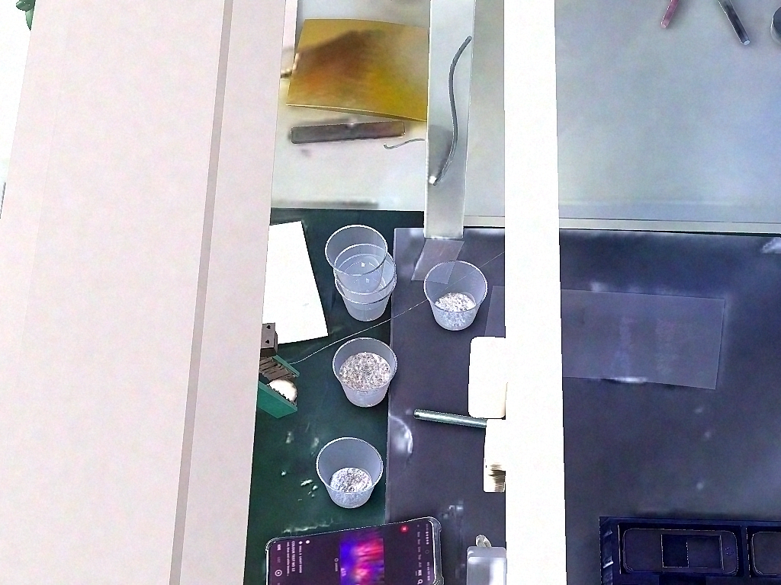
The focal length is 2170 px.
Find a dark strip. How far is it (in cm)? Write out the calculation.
Pixel: (339, 130)
Opposite edges: (291, 135), (404, 128)
Span in the image = √((404 - 291)² + (135 - 128)²) = 113 px
True span ≈ 12.6 cm
Distance = focal length · true span / span in the image = 2170 · 12.6 / 113 = 242.0 cm
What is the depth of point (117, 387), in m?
0.88
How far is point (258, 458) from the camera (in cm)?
215.1
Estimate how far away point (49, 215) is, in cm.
92.7
